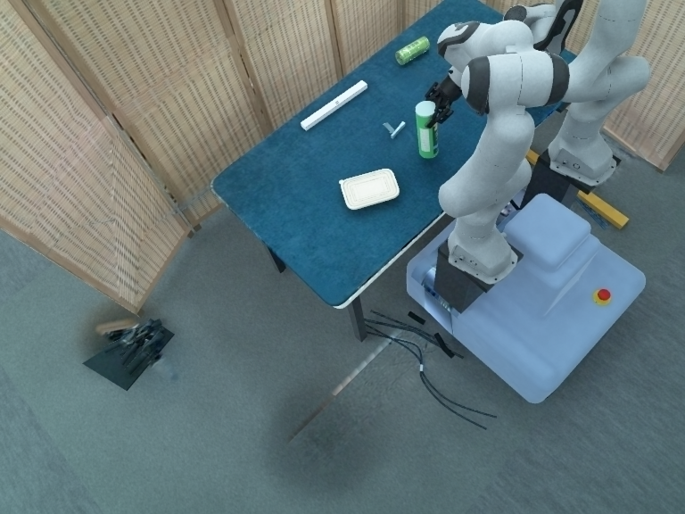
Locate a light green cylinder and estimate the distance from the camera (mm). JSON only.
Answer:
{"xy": [423, 41], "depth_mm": 2046}

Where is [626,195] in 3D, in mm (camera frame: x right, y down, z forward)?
(1360, -292, 2493)

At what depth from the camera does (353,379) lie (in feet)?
7.326

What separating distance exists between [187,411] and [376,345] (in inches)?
34.06

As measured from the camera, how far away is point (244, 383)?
2276mm

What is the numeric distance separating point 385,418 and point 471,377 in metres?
0.398

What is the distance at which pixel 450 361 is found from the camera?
7.295ft

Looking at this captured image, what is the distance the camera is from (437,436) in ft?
6.869

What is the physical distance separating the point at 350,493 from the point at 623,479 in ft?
3.370

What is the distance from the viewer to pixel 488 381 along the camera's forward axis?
2170 mm

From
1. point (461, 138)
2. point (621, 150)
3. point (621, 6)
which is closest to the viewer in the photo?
point (621, 6)

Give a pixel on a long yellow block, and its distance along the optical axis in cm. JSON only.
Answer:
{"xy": [603, 211], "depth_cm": 243.3}

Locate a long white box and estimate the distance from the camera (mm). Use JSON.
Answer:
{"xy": [342, 98], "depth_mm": 1999}

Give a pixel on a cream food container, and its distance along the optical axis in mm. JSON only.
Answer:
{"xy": [382, 181], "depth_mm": 1782}

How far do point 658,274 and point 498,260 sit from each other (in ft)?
3.911

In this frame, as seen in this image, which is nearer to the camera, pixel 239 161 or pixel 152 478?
pixel 239 161

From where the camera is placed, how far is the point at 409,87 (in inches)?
79.52

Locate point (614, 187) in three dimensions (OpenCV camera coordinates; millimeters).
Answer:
(1314, -334, 2520)

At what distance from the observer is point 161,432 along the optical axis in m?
2.218

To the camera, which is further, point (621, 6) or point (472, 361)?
point (472, 361)

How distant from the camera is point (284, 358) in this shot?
2309mm
